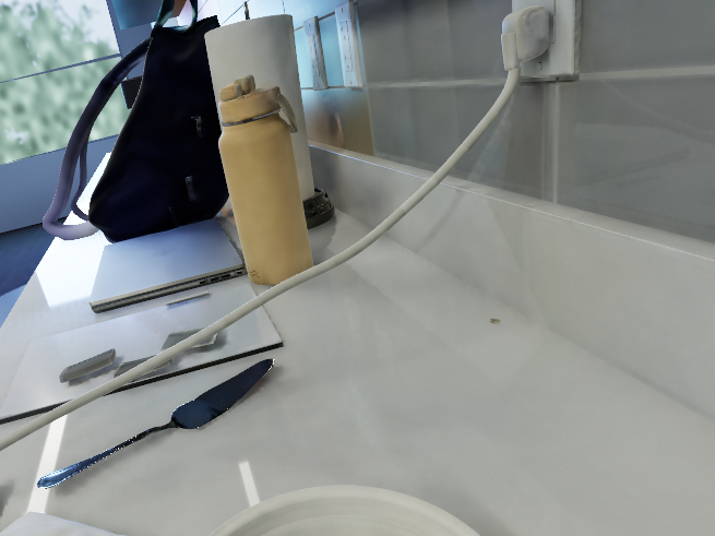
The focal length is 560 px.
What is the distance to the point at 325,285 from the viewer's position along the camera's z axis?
0.72 metres

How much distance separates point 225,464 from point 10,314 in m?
0.59

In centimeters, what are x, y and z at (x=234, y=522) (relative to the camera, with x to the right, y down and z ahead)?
(-6.3, 13.0, 26.7)

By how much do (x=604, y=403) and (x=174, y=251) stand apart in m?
0.69

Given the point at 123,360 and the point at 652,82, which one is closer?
the point at 652,82

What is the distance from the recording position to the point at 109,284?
797 mm

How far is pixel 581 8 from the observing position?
1.521ft

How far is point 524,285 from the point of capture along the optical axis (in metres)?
0.56

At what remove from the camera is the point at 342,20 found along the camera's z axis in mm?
877

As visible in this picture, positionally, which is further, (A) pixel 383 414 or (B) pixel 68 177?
(B) pixel 68 177

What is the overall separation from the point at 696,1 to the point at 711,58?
0.107ft

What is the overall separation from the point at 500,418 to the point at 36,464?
1.220 feet

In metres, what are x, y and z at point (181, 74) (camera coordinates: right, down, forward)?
(-0.324, -0.342, 1.013)

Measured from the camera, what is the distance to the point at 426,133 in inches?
28.55

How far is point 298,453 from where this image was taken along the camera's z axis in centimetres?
40.4

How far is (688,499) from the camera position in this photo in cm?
34.2

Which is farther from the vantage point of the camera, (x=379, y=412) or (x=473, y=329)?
(x=473, y=329)
